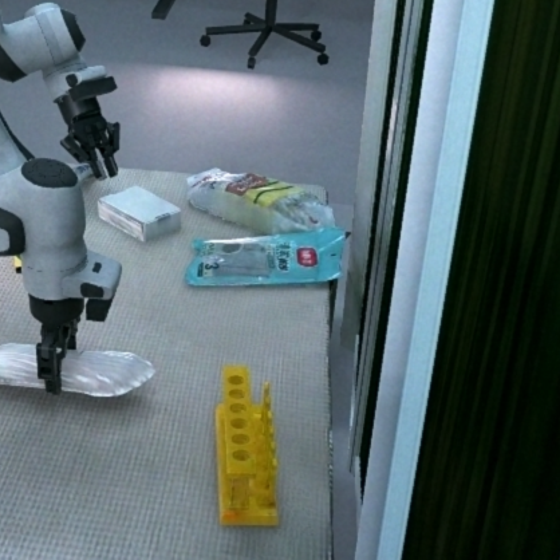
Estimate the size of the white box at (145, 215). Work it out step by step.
Real size ~ 14.8 cm
Edge pixels: (106, 195), (172, 230)
Apparent size = sqrt((172 - 106)**2 + (230 - 195)**2) = 75 px
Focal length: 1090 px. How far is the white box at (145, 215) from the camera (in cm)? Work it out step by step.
Depth = focal length * real size / apparent size = 1090 * 14.8 / 75 = 215.1 cm
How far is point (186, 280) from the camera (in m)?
1.89
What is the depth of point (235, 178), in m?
2.13
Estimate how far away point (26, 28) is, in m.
1.97
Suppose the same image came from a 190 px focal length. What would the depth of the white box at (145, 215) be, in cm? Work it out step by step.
Depth = focal length * real size / apparent size = 190 * 14.8 / 75 = 37.5 cm
